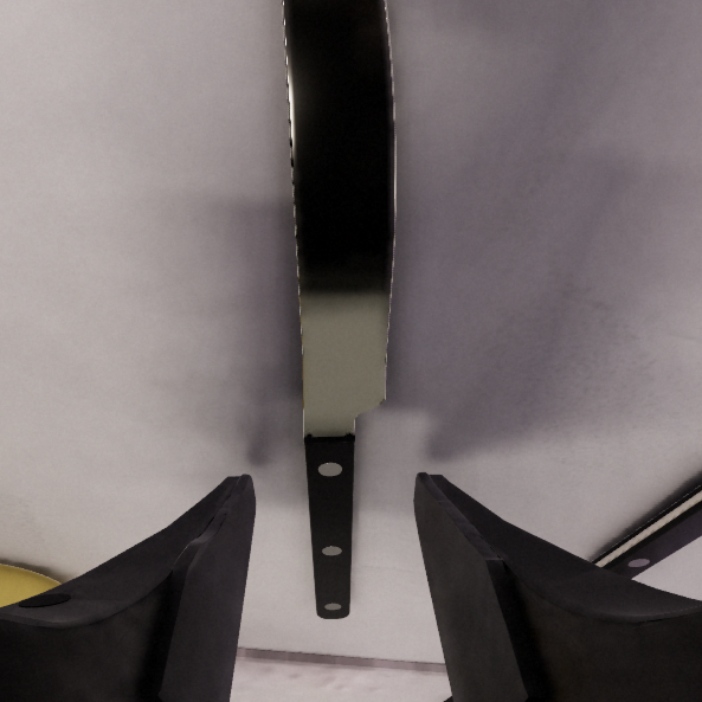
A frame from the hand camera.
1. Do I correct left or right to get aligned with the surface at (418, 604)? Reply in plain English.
That's right.
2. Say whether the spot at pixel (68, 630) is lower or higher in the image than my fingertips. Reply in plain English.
The spot at pixel (68, 630) is lower in the image.
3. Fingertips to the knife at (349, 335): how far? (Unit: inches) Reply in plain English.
Approximately 1.6 in.
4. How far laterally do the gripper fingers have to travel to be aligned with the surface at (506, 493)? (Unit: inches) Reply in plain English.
Looks like 2.1 in to the right.
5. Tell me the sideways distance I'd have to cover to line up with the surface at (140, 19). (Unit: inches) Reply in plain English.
Looks like 1.2 in to the left.
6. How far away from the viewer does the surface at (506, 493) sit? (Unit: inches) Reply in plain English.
Depth: 6.5 in.
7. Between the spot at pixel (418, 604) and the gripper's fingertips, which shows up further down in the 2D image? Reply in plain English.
In the 2D image, the spot at pixel (418, 604) appears further down.
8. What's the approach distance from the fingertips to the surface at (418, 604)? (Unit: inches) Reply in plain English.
Something like 0.5 in.
